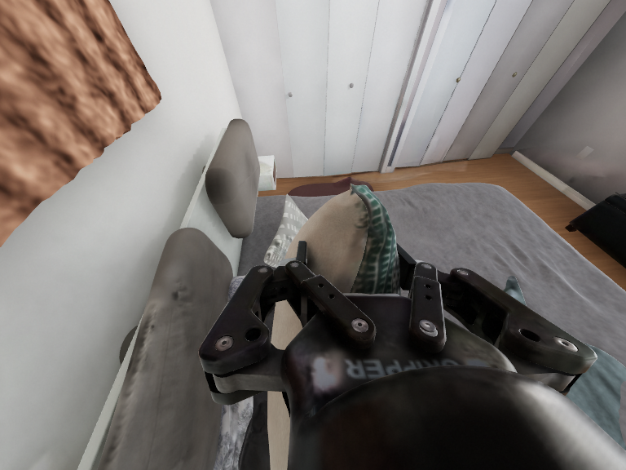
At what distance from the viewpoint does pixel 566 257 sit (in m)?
1.153

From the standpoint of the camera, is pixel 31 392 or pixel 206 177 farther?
pixel 206 177

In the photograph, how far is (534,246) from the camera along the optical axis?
3.877 feet

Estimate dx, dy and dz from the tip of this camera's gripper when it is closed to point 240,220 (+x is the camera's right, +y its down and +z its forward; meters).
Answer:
(-0.349, -0.074, 0.668)

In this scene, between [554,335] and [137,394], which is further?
[137,394]

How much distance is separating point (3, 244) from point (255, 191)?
818 mm

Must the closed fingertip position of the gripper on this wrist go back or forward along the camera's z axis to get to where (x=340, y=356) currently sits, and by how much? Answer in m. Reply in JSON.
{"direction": "back", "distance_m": 0.105}

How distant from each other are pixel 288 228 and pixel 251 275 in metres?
0.879

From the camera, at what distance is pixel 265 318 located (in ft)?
0.356

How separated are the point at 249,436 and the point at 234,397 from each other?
725 mm

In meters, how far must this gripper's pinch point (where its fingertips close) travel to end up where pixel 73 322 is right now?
0.635

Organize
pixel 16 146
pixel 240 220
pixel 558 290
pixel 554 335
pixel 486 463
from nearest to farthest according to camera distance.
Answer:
pixel 486 463 < pixel 554 335 < pixel 16 146 < pixel 240 220 < pixel 558 290

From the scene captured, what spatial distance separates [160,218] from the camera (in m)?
0.701

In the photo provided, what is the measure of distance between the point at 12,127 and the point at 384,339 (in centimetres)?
65.9

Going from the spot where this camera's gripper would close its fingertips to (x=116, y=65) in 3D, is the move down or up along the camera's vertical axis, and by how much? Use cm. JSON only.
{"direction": "up", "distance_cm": 49.9}

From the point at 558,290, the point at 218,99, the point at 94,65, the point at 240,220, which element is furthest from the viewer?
the point at 218,99

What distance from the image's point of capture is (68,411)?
1.317 ft

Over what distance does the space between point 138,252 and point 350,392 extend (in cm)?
78.4

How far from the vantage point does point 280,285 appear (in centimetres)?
11.4

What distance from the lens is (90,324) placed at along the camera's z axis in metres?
0.454

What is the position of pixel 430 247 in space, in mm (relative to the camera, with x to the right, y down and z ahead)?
(715, 77, 1163)

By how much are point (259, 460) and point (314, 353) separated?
2.335ft

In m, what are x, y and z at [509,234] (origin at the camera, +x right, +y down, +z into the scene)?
(1.270, -0.003, 1.242)

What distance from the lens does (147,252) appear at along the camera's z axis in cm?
63.1

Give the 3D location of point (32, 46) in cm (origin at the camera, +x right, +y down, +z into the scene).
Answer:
(-54.7, -36.6, 37.4)

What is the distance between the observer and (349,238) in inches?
4.96

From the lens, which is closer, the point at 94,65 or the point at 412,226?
the point at 94,65
